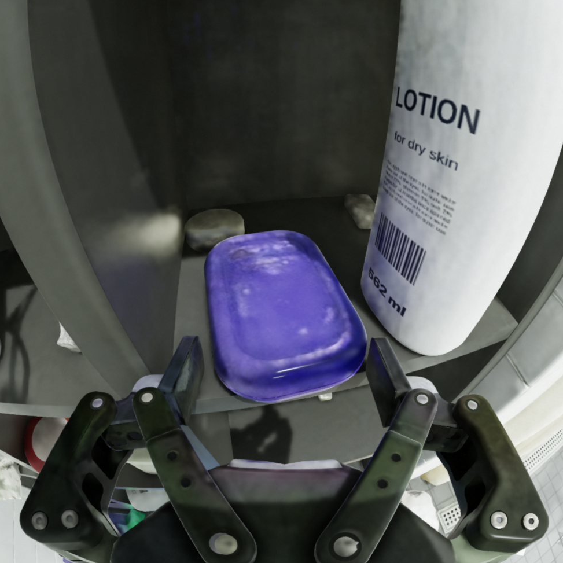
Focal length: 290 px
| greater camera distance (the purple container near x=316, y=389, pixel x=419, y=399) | The purple container near x=316, y=389. |
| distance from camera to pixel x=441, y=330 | 0.126m. |
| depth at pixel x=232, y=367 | 0.110m. |
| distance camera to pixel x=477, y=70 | 0.061m. |
